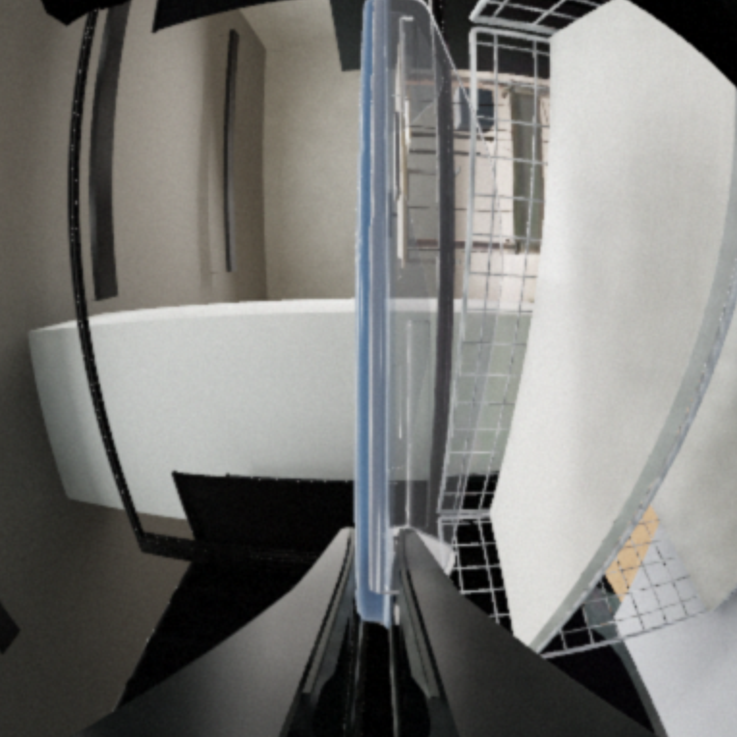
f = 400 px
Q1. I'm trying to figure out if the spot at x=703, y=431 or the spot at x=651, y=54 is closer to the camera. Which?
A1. the spot at x=651, y=54

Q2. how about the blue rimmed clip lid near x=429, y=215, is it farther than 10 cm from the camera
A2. no

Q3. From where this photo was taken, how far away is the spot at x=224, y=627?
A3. 102.4 cm

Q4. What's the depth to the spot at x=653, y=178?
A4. 10.9 cm

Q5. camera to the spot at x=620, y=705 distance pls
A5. 64.5 cm

